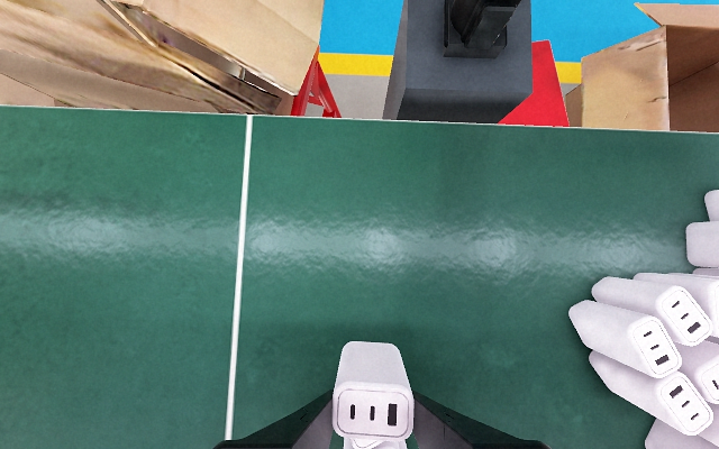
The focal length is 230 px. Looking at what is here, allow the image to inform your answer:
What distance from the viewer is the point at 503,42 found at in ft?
0.769

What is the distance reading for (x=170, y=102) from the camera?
1.001 feet

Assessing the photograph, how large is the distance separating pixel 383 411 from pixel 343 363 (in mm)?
36

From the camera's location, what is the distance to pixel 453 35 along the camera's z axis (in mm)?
235

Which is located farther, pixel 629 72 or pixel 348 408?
pixel 629 72

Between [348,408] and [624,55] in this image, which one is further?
[624,55]

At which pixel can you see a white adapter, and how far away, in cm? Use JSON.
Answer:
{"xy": [693, 412], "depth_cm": 17.0}

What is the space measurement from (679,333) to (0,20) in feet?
1.996

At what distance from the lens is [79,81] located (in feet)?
0.955

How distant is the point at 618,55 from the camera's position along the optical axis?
718 mm

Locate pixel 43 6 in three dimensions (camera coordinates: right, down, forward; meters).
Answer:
(-0.250, -0.173, 0.178)

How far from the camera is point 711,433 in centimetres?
17.7

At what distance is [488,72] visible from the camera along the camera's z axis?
0.249 meters

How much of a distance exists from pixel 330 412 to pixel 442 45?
34.6 cm

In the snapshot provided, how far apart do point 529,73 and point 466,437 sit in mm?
332

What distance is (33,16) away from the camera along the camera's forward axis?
18.7cm

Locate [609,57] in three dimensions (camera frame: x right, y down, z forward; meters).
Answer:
(0.813, -0.543, 0.732)

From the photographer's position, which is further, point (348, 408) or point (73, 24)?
point (73, 24)
